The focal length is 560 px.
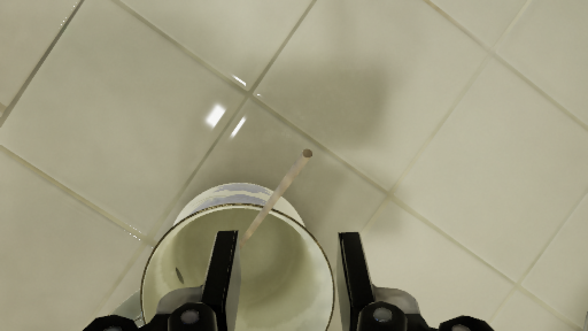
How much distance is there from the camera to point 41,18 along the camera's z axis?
0.332 metres

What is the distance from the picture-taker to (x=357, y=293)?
15.3 cm

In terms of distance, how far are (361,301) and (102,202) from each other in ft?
0.797

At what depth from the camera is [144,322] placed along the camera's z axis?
25.9cm

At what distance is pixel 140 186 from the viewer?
0.351m

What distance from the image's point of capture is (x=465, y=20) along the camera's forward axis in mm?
356

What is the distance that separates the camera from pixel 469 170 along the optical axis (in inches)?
14.56

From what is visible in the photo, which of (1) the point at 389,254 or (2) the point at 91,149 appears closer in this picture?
(2) the point at 91,149

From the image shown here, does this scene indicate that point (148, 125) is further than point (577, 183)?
No

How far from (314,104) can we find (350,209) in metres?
0.072

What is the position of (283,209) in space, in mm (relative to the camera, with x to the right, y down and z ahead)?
(-6, 23, 291)

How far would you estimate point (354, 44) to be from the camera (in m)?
0.351

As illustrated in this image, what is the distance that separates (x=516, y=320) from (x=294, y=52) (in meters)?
0.236

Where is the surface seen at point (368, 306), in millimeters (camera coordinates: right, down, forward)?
(19, 36, 144)

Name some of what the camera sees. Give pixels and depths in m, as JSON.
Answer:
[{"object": "wooden chopstick", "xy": [275, 195], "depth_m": 0.234}]

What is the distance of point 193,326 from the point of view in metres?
0.138

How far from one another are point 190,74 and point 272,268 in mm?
132

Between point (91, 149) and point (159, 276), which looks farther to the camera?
point (91, 149)
